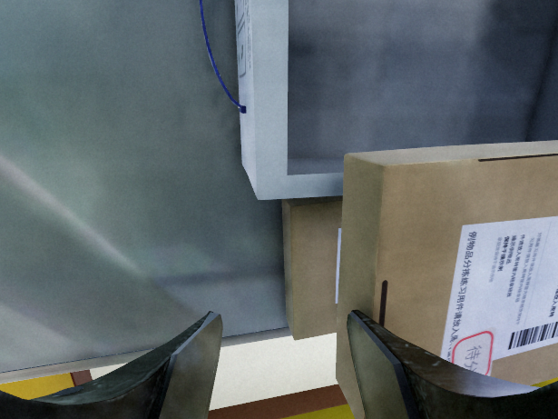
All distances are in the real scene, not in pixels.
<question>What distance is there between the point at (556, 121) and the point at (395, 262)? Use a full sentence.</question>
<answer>The point at (556, 121) and the point at (395, 262) sit about 10.1 inches from each other.</answer>
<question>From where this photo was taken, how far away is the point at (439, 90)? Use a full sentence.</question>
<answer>The camera is separated from the point at (439, 90) by 9.9 inches.</answer>
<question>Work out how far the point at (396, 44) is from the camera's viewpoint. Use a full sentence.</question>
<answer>The image puts the point at (396, 44) at a depth of 9.1 inches.</answer>
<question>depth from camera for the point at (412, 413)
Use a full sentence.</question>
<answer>In this image, the depth of the point at (412, 413) is roughly 2.9 inches.</answer>
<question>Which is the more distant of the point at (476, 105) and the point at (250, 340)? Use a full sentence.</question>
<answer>Of the pair the point at (476, 105) and the point at (250, 340), the one farther out is the point at (250, 340).</answer>
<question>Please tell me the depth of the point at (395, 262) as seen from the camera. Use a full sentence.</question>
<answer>From the viewpoint of this photo, the point at (395, 262) is 4.6 inches away.</answer>
